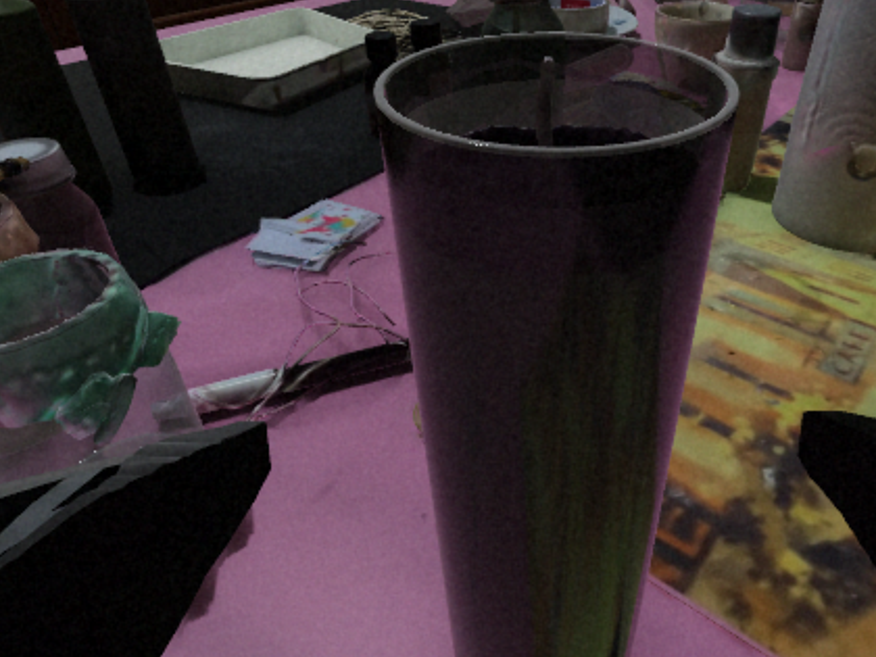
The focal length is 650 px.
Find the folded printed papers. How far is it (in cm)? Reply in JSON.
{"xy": [293, 232], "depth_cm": 33.1}
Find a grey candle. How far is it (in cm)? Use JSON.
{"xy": [124, 44], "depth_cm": 34.5}
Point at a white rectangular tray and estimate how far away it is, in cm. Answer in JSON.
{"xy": [288, 74], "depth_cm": 47.1}
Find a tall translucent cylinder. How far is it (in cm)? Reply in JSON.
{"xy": [520, 253], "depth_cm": 6.7}
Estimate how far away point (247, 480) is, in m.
0.09
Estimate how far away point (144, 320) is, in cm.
18.0
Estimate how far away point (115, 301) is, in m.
0.17
